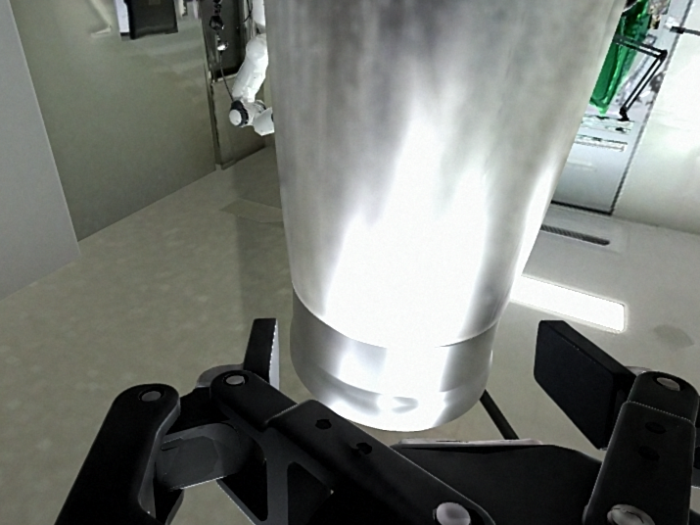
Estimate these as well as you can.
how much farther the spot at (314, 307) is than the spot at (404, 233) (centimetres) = 3.2
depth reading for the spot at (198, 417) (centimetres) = 10.4
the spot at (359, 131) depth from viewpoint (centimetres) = 10.8
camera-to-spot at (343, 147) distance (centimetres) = 11.3
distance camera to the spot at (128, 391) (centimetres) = 10.2
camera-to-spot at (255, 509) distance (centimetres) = 10.3
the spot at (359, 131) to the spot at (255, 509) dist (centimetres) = 8.7
